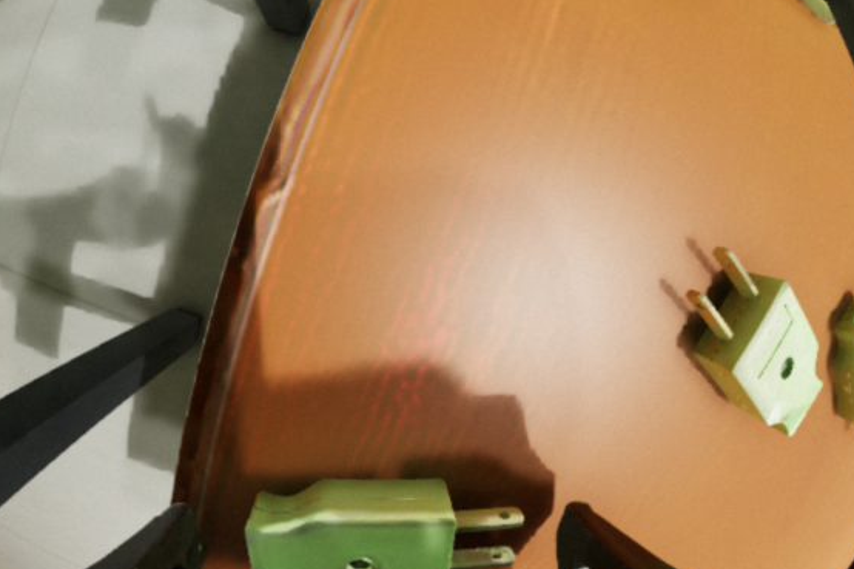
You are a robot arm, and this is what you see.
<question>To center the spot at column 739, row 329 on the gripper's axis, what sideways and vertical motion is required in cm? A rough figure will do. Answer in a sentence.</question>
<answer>Go 9 cm right and 5 cm up.</answer>
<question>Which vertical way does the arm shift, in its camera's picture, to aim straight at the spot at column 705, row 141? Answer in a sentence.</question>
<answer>Camera frame says up.</answer>
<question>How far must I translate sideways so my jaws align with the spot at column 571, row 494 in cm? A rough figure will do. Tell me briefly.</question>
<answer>5 cm right, approximately.</answer>
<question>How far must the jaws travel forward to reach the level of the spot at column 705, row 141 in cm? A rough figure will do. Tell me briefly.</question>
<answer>3 cm.</answer>
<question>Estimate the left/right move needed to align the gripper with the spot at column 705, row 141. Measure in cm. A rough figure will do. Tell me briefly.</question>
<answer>Looks like 8 cm right.</answer>
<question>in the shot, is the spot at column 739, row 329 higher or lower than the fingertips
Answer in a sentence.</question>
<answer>The spot at column 739, row 329 is higher in the shot.</answer>
